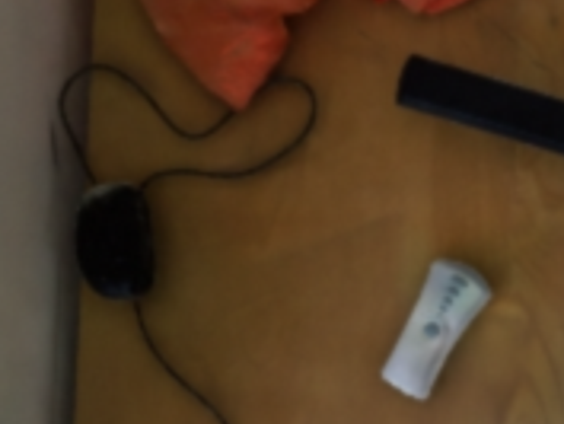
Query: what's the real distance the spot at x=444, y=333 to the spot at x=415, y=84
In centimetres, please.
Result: 23 cm
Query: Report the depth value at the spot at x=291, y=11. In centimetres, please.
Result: Looks like 145 cm.
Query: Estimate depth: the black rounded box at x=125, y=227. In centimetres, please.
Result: The depth is 145 cm.
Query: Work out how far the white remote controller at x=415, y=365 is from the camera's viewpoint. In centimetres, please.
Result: 139 cm.
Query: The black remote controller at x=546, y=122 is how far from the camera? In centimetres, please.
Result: Maybe 134 cm.
